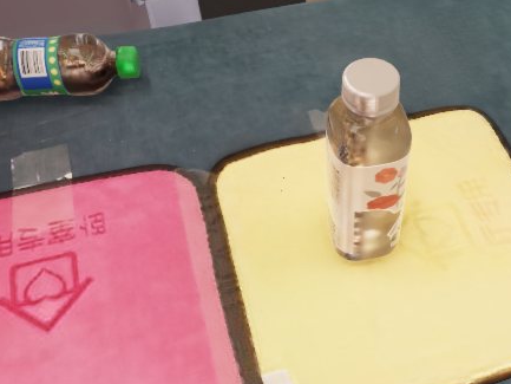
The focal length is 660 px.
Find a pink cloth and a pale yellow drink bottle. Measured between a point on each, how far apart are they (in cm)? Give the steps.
Pink cloth: at (41, 369), depth ≈ 50.9 cm
Pale yellow drink bottle: at (354, 197), depth ≈ 49.4 cm
Offset in the image plane ≈ 27.3 cm
Depth offset = 50.9 - 49.4 = 1.5 cm
Distance = sqrt(offset in the image plane^2 + depth offset^2) = sqrt(27.3^2 + 1.5^2) = 27.3 cm
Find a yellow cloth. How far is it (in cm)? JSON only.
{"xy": [503, 317], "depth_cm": 54.5}
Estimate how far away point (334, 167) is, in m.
0.482
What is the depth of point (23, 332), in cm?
52.6
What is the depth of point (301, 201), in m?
0.608
